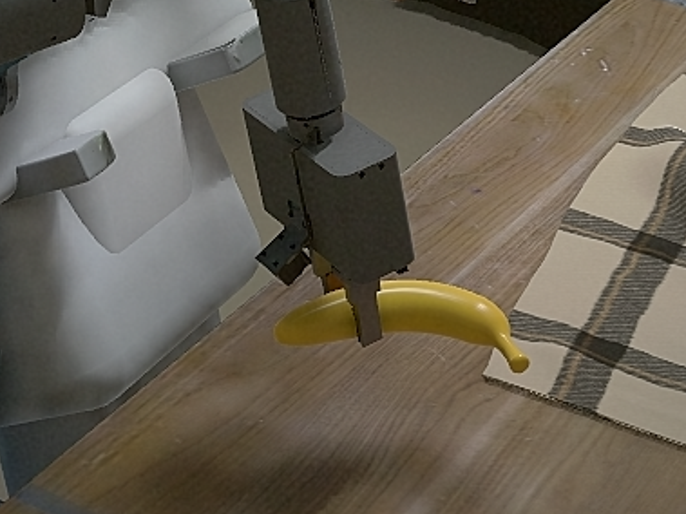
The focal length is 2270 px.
Operator: Compute the depth of the yellow toy banana at pixel (485, 319) in camera coordinates.
(A) 1.5 m (B) 5.0 m (C) 2.8 m
Robot: A
Operator: Estimate the distance from the camera to the point at (118, 236).
(A) 0.5 m (B) 2.0 m (C) 1.0 m (D) 0.2 m
Robot: B
Operator: distance from camera to the point at (102, 145)?
(A) 1.9 m (B) 3.7 m
Robot: A
Operator: So how far away from us is the point at (212, 266) in this picture?
(A) 3.8 m (B) 2.1 m (C) 1.2 m
Robot: B
Operator: does the point at (223, 221) sit further than 4.7 m away from the lens
(A) Yes (B) No
Robot: B
Operator: How far is the point at (266, 15) from me, looking through this camera?
(A) 6.0 m (B) 0.7 m (C) 2.9 m (D) 1.4 m
Robot: D
